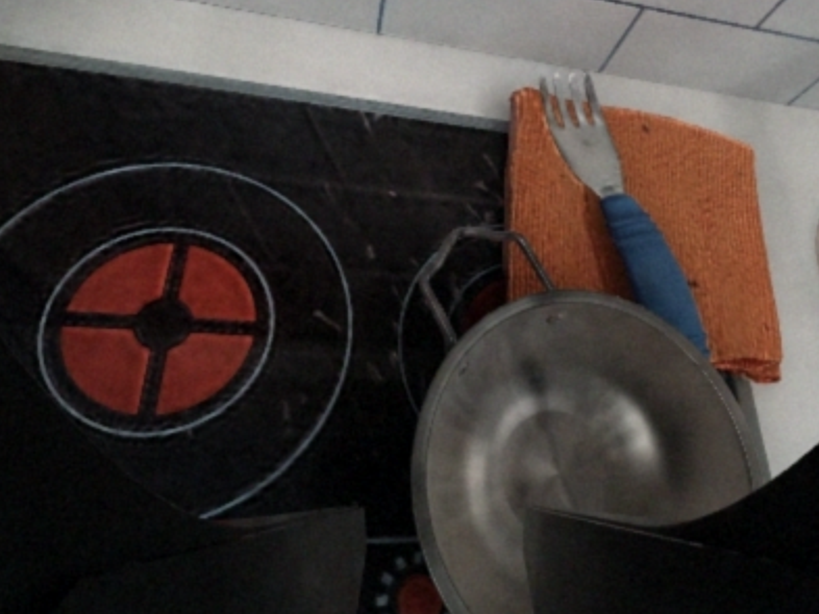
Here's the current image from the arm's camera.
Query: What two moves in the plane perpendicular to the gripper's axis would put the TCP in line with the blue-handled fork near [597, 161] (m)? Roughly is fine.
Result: right by 0.06 and up by 0.06
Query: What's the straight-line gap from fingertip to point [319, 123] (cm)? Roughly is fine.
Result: 14
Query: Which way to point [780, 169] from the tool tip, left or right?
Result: right
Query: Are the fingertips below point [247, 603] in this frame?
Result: No
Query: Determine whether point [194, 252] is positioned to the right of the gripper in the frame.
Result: No
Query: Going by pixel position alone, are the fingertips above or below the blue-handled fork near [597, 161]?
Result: Below
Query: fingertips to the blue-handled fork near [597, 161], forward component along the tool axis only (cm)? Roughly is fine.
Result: 11
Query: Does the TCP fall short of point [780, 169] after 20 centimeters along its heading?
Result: No
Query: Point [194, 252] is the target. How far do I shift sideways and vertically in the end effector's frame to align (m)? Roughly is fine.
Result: left by 0.08 and up by 0.04
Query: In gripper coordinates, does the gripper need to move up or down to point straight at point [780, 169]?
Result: up
